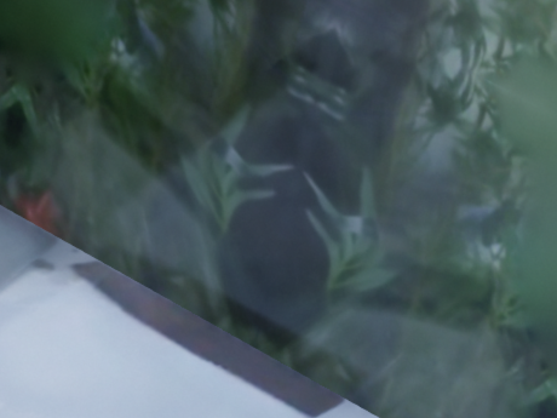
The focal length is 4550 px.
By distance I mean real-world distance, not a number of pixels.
Between the point at (246,17) and the point at (171,179), how far is it? Tell me briefly. Answer: 0.2 m or so.
Quick one: depth of the point at (252,16)? Answer in a sentence. Answer: It's 4.1 m away.
depth of the point at (28,201)
Tell me briefly. Answer: Looks like 4.4 m.
The point at (452,245) from the point at (389,307), distance? Answer in a sentence. Answer: The distance is about 0.1 m.
Quick one: depth of the point at (97,185)? Answer in a sentence. Answer: The depth is 4.3 m.
what is distance of the point at (389,307) to the camera
Answer in a sentence. Answer: The depth is 4.2 m.
Please tell me the depth of the point at (171,179) as seen from the camera. Answer in a sentence. Answer: I'd say 4.3 m.
What depth would a depth sensor at the camera report for the point at (246,17)? Answer in a sentence. Answer: The point at (246,17) sits about 4.1 m away.
